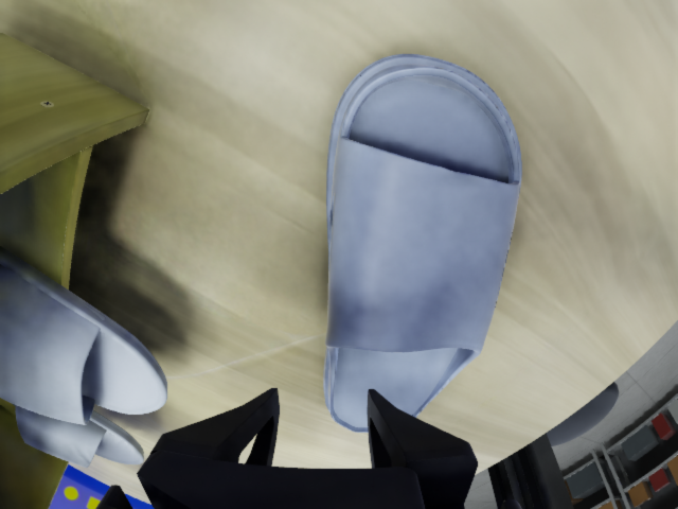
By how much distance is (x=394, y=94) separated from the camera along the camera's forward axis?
141 mm

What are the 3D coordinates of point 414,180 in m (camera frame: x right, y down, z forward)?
(0.030, -0.029, 0.131)

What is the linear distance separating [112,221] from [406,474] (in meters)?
0.218

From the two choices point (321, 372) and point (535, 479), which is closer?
point (321, 372)

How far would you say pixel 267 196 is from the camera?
184 mm

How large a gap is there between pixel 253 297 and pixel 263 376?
3.28 inches

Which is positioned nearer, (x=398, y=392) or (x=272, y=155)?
(x=272, y=155)

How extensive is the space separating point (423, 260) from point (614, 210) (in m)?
0.165

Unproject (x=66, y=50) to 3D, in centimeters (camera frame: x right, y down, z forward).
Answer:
(-16.2, -12.1, 13.1)

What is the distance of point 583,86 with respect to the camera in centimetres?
14.4

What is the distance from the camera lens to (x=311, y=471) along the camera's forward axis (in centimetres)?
7.0

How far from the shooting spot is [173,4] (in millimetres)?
127

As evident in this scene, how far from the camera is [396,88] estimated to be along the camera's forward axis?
0.139 metres

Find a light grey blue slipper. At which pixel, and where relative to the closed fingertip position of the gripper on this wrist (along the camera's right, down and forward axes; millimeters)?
(49,349), offset (-143, -19, -23)

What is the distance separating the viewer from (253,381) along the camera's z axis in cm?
26.6

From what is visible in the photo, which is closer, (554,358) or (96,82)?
(96,82)

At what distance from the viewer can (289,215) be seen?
0.190 metres
